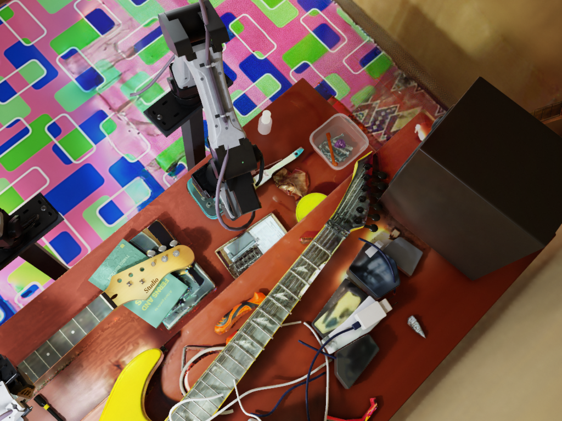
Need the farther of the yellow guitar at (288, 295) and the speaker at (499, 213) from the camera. yellow guitar
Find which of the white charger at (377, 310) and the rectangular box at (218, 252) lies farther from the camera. rectangular box
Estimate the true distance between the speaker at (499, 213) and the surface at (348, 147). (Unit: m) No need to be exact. 0.61
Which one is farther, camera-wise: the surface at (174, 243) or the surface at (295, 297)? surface at (174, 243)
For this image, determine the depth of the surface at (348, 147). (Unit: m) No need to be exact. 1.44
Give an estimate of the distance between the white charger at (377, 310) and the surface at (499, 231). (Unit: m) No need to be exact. 0.25
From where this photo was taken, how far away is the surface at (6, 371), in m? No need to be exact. 1.03
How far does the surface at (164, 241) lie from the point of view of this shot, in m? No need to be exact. 1.33
